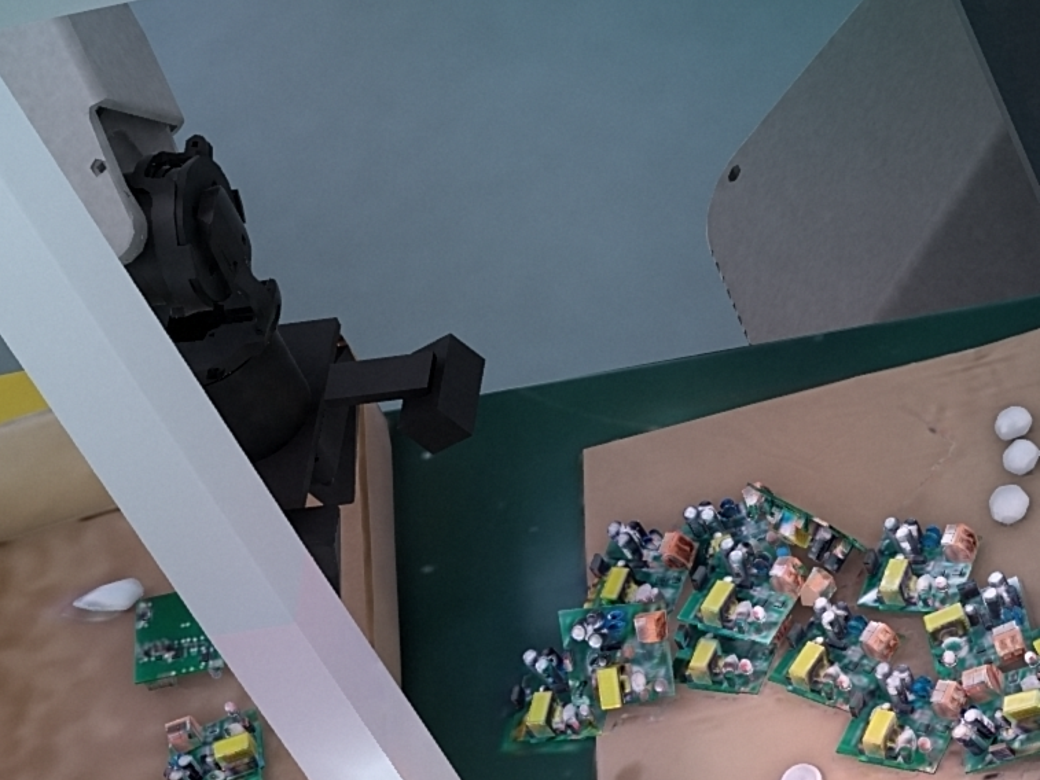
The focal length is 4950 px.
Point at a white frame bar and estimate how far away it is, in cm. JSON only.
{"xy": [73, 342], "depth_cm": 179.4}
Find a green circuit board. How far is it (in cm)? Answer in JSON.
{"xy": [838, 657], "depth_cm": 221.4}
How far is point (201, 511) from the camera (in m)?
1.867
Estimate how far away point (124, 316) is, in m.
1.809
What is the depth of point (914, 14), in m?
2.852
